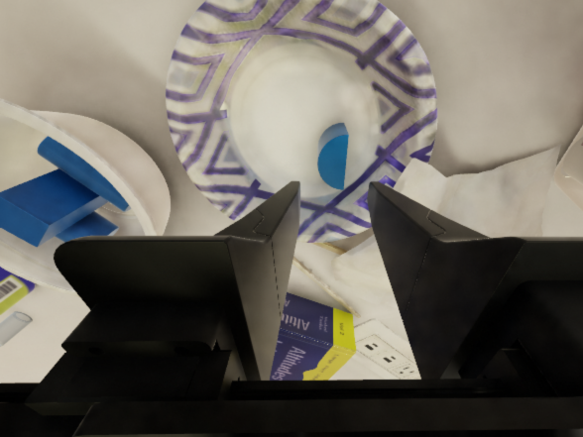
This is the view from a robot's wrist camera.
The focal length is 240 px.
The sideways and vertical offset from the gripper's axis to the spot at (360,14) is 1.1 centimeters right and 7.0 centimeters up.
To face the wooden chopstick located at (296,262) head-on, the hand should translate 2.7 centimeters left and 11.7 centimeters down.
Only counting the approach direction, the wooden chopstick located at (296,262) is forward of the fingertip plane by 6.7 centimeters.
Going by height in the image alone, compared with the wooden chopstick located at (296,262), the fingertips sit higher.
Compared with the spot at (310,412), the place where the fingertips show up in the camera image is higher.
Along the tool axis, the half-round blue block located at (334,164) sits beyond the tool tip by 3.7 centimeters.
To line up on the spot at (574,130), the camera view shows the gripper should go up.
